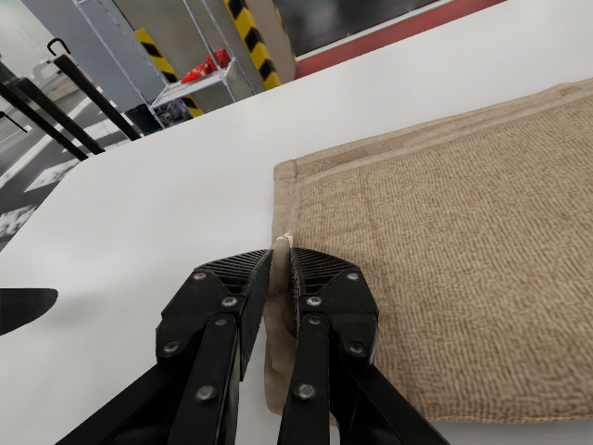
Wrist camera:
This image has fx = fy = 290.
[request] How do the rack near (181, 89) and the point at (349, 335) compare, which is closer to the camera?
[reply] the point at (349, 335)
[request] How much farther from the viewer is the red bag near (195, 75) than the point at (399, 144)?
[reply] 1.487m
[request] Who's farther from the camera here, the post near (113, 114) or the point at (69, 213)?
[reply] the post near (113, 114)
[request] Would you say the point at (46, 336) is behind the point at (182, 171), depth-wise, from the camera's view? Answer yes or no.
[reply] no
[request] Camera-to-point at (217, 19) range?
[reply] 1.674m
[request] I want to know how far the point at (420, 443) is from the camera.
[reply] 0.054m
